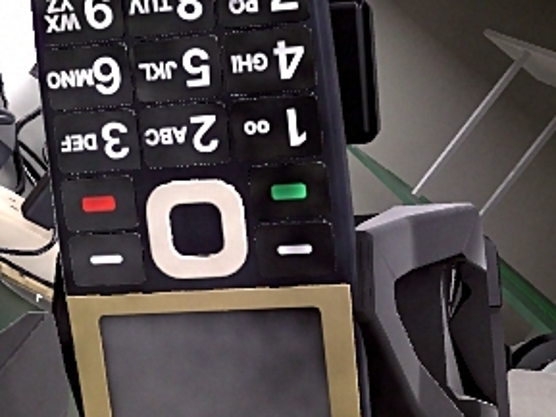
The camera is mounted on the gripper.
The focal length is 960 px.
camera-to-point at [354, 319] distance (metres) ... 0.151
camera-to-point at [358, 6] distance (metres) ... 0.263
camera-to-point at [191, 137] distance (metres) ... 0.148
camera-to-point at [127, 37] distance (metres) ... 0.147
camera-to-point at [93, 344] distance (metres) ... 0.160
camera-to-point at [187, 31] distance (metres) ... 0.145
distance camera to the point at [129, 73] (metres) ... 0.148
